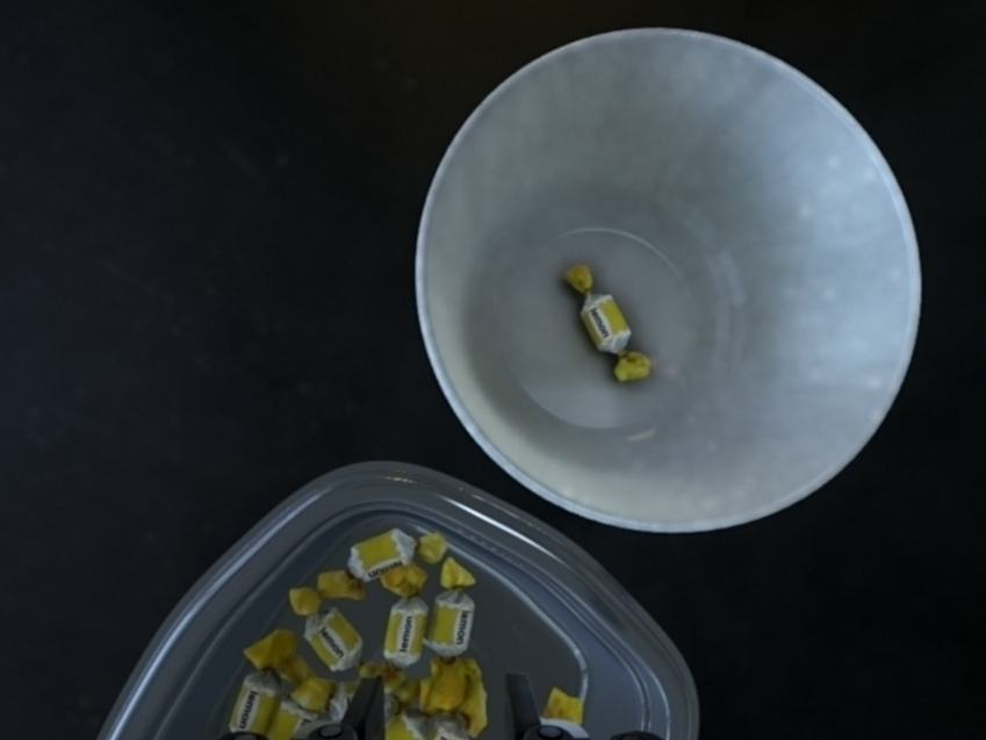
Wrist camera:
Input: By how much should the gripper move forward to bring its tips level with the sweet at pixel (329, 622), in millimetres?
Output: To be level with the sweet at pixel (329, 622), the gripper must still advance 37 millimetres.
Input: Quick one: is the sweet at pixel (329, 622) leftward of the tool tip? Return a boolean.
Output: True
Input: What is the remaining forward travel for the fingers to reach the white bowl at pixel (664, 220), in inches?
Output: The forward distance from the fingertips along the gripper's axis to the white bowl at pixel (664, 220) is 2 inches.
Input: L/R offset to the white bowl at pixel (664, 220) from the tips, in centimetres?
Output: Taken left-right from the claw, the white bowl at pixel (664, 220) is located 10 centimetres to the right.
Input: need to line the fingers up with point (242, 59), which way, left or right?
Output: The side of the gripper that point (242, 59) is on is the left.
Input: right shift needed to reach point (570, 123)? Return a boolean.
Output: True
